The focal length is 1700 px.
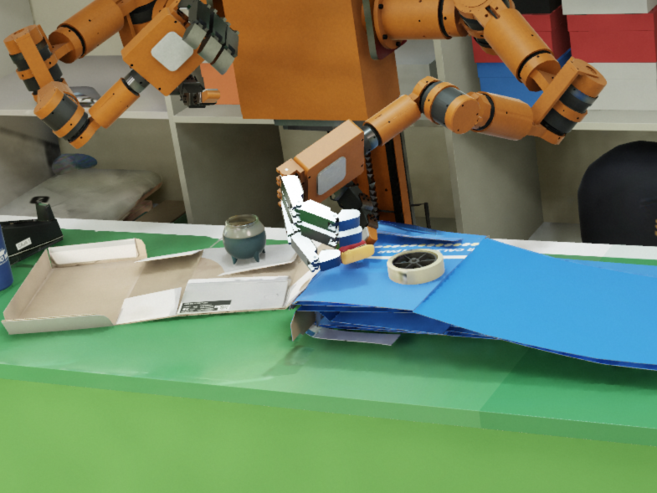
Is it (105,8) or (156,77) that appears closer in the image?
(156,77)

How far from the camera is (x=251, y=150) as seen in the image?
4.627 m

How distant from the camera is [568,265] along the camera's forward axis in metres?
2.812

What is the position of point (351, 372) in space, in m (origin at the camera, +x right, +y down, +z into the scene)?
(0.037, 0.202, 2.718)

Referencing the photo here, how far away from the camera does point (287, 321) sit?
2.942 meters

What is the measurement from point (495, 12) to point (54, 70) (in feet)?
2.941

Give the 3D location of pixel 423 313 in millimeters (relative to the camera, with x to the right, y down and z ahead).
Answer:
(148, 104, 2641)

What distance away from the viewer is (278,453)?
276.4cm

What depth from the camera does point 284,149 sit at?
4774 mm

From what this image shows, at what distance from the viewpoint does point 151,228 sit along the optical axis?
348.1 cm

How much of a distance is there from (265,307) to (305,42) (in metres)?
0.679

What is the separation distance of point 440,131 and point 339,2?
3.983 feet

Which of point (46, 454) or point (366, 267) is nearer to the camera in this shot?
point (366, 267)

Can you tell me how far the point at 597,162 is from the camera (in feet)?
12.944

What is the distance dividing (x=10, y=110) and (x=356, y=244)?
1.970 meters

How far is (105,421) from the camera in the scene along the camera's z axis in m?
2.911

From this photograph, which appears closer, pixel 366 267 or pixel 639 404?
pixel 639 404
